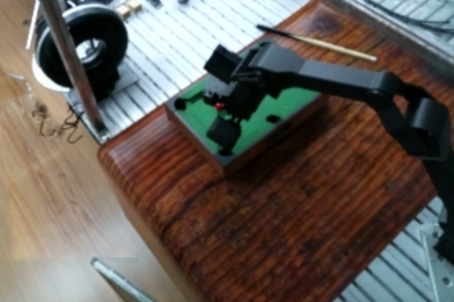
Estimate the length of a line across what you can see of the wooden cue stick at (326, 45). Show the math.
Real span ≈ 34.3 cm
Edge pixels: (255, 25), (377, 60)
Span in pixels = √((377 - 255)² + (60 - 25)²) = 127 px
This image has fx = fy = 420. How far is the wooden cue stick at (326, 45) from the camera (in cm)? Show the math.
Depth = focal length · real span / span in pixels = 420 · 34.3 / 127 = 113.4 cm
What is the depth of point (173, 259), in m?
0.942
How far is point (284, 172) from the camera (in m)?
0.990
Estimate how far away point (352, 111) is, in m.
1.067
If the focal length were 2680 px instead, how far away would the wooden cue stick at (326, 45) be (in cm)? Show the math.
Depth = focal length · real span / span in pixels = 2680 · 34.3 / 127 = 723.8 cm
